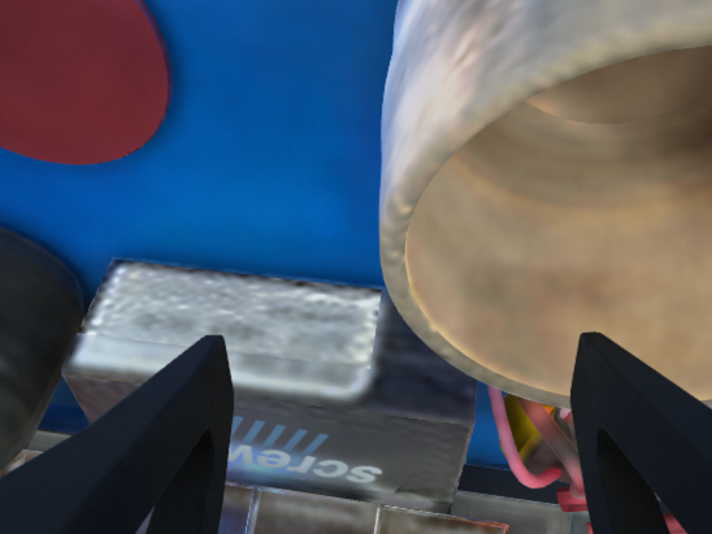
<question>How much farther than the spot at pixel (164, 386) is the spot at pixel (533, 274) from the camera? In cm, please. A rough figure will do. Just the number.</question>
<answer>8</answer>
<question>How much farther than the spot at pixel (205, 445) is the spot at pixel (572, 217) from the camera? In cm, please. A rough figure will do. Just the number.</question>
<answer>8</answer>
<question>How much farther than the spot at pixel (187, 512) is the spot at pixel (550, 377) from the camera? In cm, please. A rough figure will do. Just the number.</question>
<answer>5</answer>
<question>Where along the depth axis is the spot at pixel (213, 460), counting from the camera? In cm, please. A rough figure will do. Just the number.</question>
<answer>11</answer>
